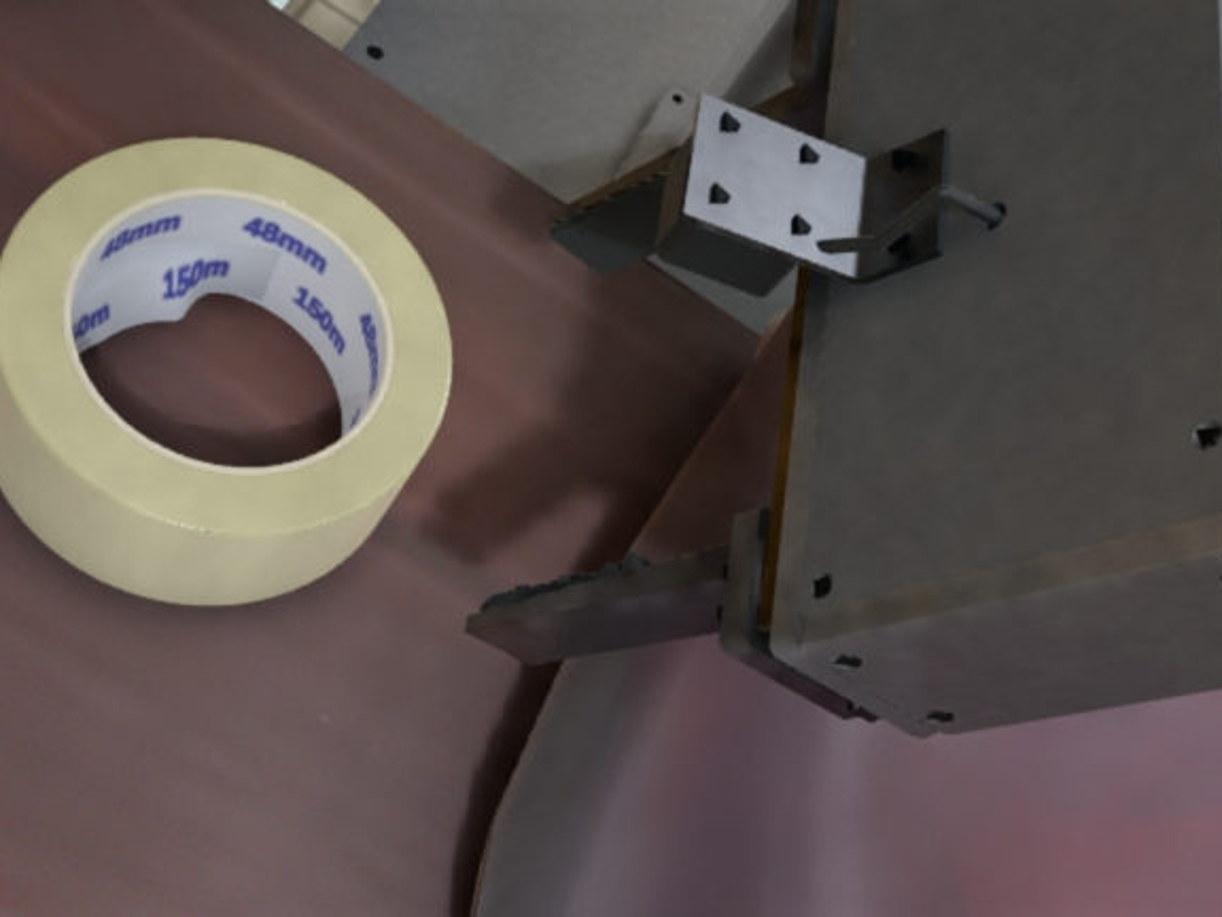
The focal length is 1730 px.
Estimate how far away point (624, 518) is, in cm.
50.2
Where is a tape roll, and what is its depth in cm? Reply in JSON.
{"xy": [172, 521], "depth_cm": 39.5}
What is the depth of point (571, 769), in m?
0.412
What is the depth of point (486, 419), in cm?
49.7
